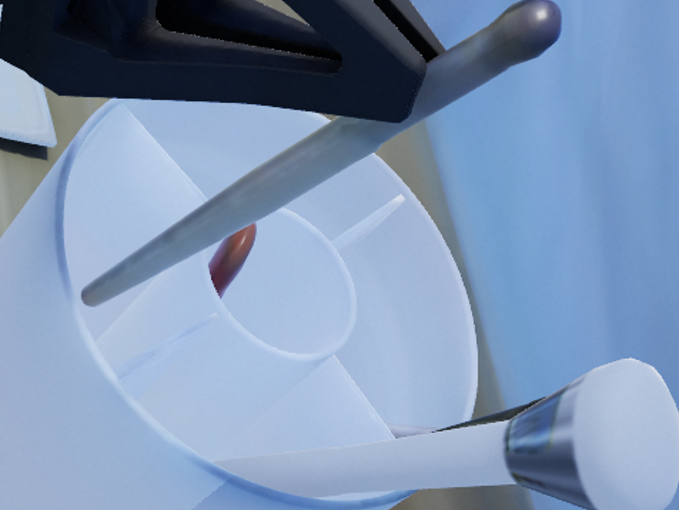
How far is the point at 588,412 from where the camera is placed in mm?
338

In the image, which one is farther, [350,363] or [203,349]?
[350,363]

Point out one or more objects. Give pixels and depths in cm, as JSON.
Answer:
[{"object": "slender grey brown stick", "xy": [485, 62], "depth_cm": 30.6}, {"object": "large white handled brush", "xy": [581, 440], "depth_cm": 33.7}]

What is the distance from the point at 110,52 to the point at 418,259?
0.146m

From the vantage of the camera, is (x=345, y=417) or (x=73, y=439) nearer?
(x=73, y=439)

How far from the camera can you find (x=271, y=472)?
1.299ft

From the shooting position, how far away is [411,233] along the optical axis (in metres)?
0.454

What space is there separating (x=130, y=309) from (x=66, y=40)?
4.42 inches

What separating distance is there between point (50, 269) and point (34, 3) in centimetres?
7.0

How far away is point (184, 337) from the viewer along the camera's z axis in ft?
1.256

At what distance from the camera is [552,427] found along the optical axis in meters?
0.344

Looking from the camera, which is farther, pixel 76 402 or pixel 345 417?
pixel 345 417

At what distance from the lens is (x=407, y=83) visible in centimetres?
31.4

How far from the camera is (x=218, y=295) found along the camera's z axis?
400 mm

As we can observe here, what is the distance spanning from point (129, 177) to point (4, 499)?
8.5 centimetres

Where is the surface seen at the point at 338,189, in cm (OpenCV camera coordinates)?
(0.0, -1.8, 46.1)

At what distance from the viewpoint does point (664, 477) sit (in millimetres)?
341

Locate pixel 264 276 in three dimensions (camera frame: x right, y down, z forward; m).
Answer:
(-0.020, 0.006, 0.438)
